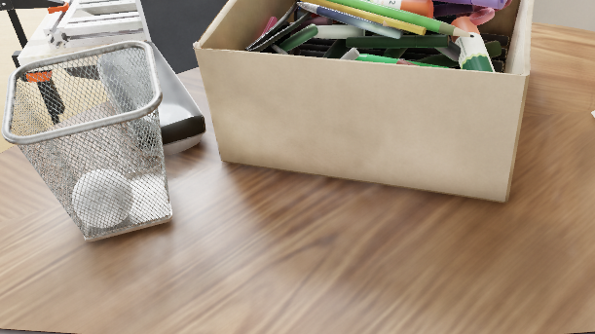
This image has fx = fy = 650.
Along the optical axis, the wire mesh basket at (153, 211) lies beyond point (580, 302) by ten centimetres.
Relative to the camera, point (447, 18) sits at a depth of fifty-nine centimetres.
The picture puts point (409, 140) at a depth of forty-six centimetres.
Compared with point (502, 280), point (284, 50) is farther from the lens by fourteen centimetres.
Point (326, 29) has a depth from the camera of fifty-six centimetres.
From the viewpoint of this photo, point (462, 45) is fifty-two centimetres away.
